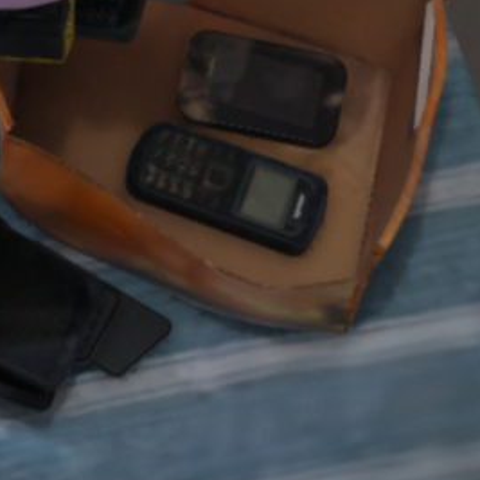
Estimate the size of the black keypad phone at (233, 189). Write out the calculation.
Physical size ≈ 10.5 cm
Edge pixels: (131, 152), (321, 221)
Apparent size = sqrt((321 - 131)^2 + (221 - 152)^2) = 202 px
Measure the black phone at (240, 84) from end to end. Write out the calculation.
Physical size ≈ 8.6 cm
Edge pixels: (181, 72), (341, 106)
Apparent size = sqrt((341 - 181)^2 + (106 - 72)^2) = 164 px
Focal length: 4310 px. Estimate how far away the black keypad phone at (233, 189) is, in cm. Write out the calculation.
Depth = focal length * physical size / apparent size = 4310 * 10.5 / 202 = 224.0 cm
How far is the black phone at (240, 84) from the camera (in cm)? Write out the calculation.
Depth = focal length * physical size / apparent size = 4310 * 8.6 / 164 = 226.0 cm
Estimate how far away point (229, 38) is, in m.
2.281
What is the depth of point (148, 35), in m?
2.289
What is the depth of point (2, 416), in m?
2.214
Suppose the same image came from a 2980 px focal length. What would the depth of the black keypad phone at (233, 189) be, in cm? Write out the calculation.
Depth = focal length * physical size / apparent size = 2980 * 10.5 / 202 = 154.9 cm
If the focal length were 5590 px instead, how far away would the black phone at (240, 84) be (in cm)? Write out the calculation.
Depth = focal length * physical size / apparent size = 5590 * 8.6 / 164 = 293.1 cm
